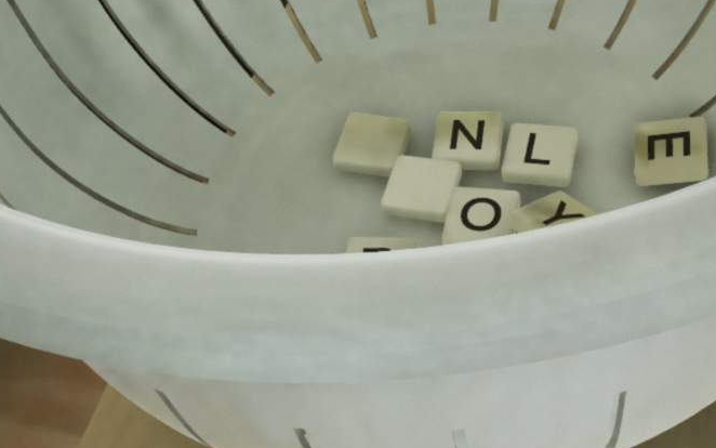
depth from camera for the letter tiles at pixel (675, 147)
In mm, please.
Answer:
325 millimeters
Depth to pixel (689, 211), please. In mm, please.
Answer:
149 millimeters
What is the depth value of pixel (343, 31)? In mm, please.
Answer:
376 millimeters
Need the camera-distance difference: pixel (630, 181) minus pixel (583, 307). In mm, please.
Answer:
187 millimeters
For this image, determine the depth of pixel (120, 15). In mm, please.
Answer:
343 millimeters
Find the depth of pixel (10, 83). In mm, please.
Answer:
304 millimeters
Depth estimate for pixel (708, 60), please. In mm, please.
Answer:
339 millimeters
